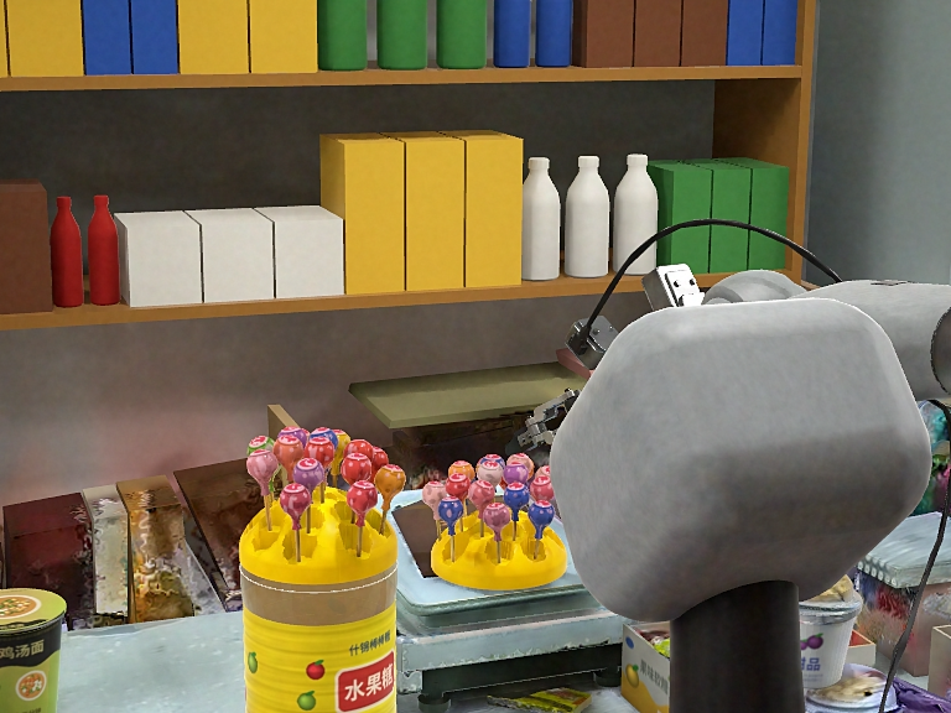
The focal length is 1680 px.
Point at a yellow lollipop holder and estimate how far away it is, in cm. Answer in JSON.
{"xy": [463, 552], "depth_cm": 167.4}
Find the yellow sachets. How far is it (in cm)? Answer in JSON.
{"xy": [575, 702], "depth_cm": 164.4}
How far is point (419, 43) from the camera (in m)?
2.47
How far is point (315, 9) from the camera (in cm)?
240.1
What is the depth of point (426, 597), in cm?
162.6
